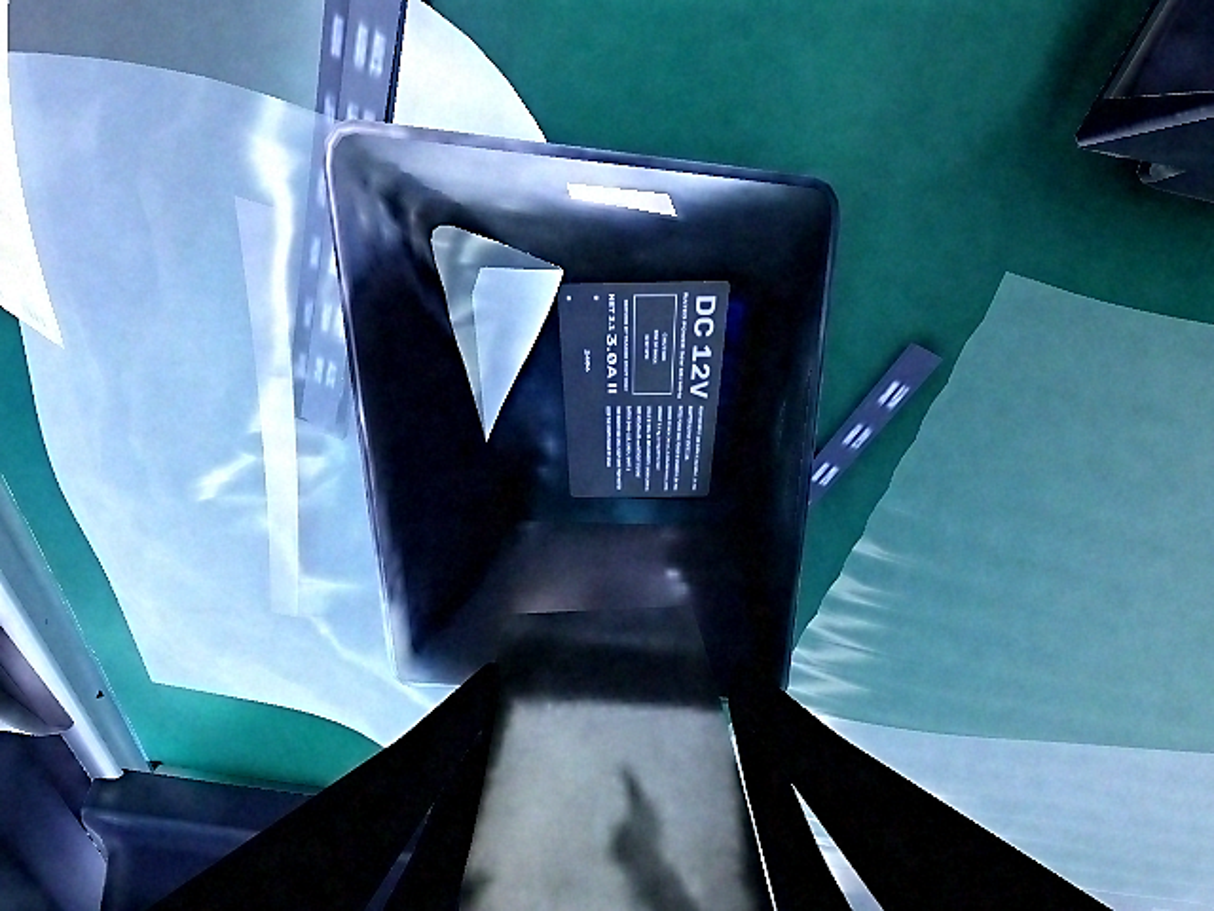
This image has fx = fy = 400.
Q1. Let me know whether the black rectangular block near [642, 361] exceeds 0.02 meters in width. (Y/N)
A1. Y.

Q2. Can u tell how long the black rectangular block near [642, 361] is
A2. 0.069 meters, roughly.

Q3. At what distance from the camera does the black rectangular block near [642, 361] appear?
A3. 0.124 meters, roughly.

